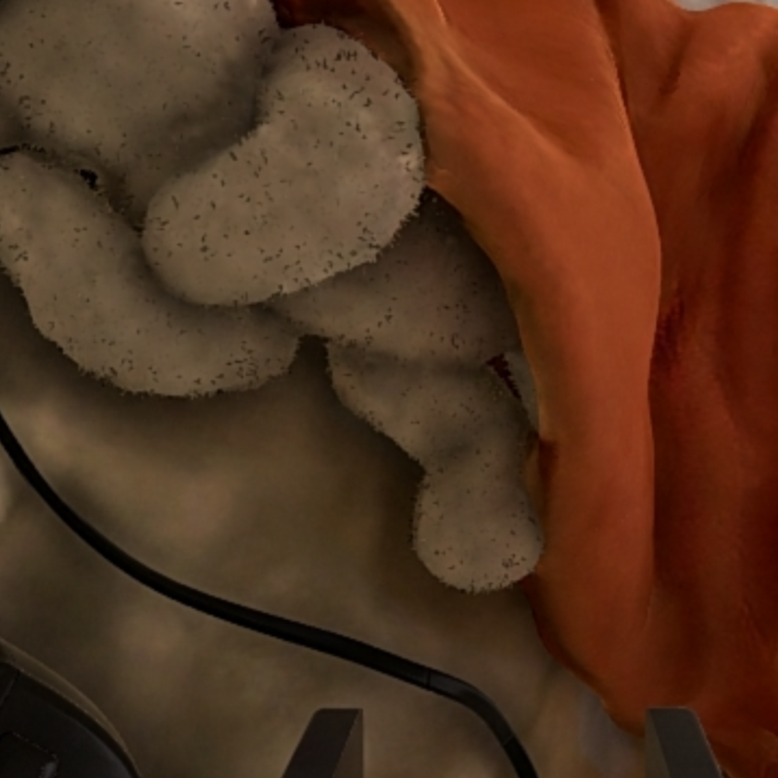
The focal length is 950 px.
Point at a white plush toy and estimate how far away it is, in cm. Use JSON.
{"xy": [144, 79], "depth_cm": 18.3}
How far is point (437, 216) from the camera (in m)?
0.219
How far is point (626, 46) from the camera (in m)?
0.323
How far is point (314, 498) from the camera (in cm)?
24.7
